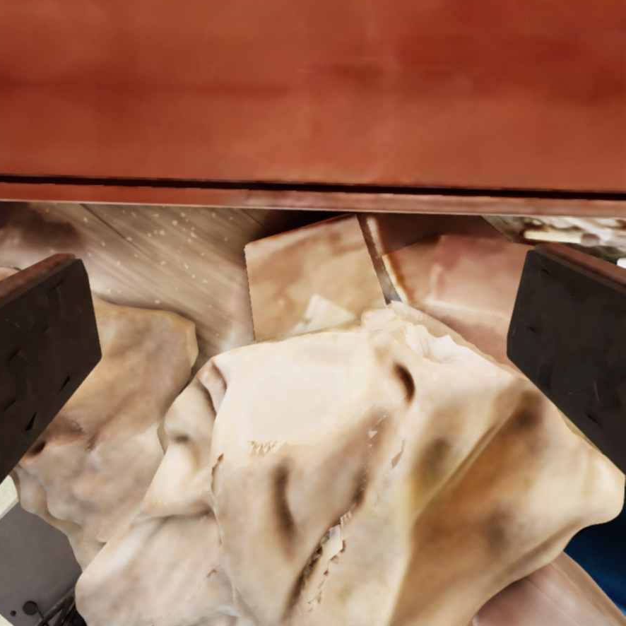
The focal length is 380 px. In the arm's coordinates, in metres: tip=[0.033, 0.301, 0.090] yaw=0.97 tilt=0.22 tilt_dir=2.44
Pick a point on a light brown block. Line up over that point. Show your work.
Light brown block: at (327, 292)
Going straight down, the gripper lands at: (285, 256)
Error right in the image ≈ 0.020 m
Error up in the image ≈ -0.018 m
Image right, in the arm's axes = (cos(yaw), sin(yaw)) = (cos(0.97), sin(0.97)) = (0.565, 0.825)
Image up, in the arm's axes = (-sin(yaw), cos(yaw)) = (-0.825, 0.565)
Move = error right * image right + error up * image up = 0.020 * (0.565, 0.825) + (-0.018) * (-0.825, 0.565) = (0.026, 0.006) m
Goal = tip + move = (0.033, 0.301) + (0.026, 0.006) = (0.059, 0.307) m
Distance to move = sqrt(0.026^2 + 0.006^2) = 0.027 m
Lined up already (within 0.02 m)? 0.027 >= 0.02, so no
